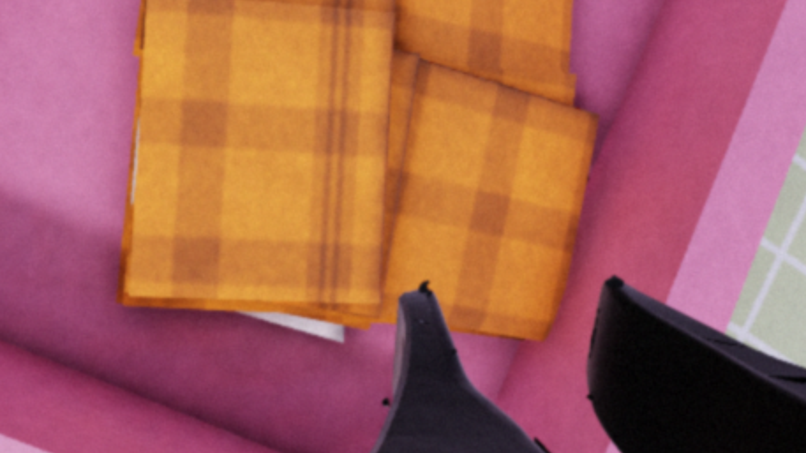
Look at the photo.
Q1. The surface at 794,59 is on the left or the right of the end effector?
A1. right

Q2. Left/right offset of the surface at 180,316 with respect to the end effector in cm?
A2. 7.9 to the left

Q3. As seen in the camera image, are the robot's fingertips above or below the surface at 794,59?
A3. below

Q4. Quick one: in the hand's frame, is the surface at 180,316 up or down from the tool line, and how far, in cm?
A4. 5.7 down

